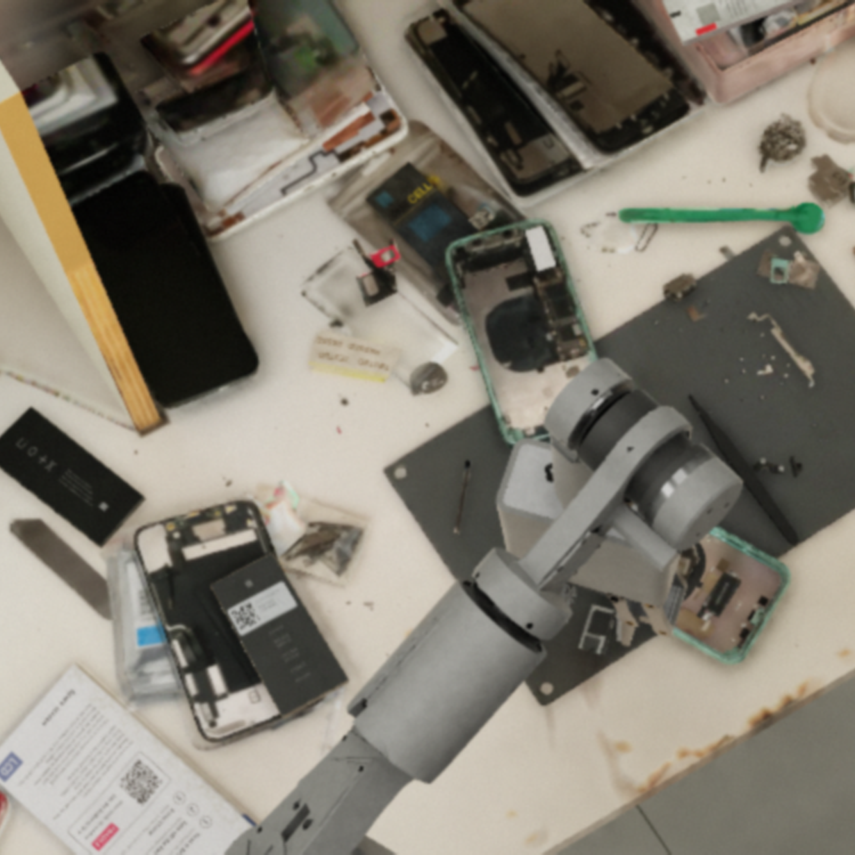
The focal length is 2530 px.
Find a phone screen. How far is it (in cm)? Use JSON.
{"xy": [599, 95], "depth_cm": 168.6}
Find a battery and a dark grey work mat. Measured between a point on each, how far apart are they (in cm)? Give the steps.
Battery: pixel (285, 620), depth ≈ 156.6 cm
Dark grey work mat: pixel (706, 333), depth ≈ 164.4 cm
Offset in the image plane ≈ 32.2 cm
Depth offset = 164.4 - 156.6 = 7.8 cm
Total distance = √(offset in the image plane² + depth offset²) = √(32.2² + 7.8²) = 33.1 cm
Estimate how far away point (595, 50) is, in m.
1.700
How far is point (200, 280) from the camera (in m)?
1.656
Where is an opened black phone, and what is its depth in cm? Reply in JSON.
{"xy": [227, 692], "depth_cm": 155.6}
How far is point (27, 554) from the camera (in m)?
1.608
